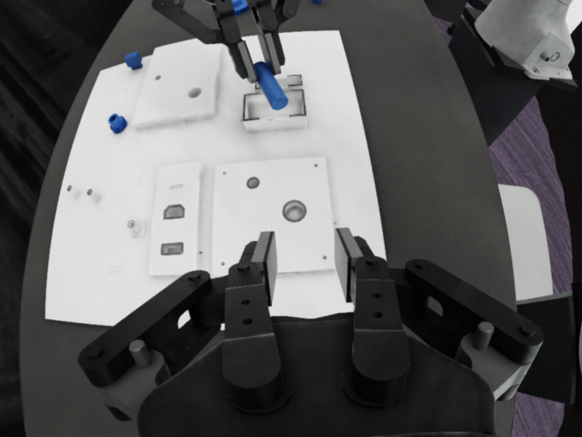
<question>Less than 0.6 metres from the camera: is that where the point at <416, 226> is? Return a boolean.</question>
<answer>true</answer>
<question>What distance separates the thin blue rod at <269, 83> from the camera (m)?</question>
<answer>0.221 metres</answer>
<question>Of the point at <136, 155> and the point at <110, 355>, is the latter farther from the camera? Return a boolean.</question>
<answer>false</answer>
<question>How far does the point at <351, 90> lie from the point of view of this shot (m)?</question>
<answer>0.326 metres</answer>
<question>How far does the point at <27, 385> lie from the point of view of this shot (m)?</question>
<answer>0.228 metres</answer>
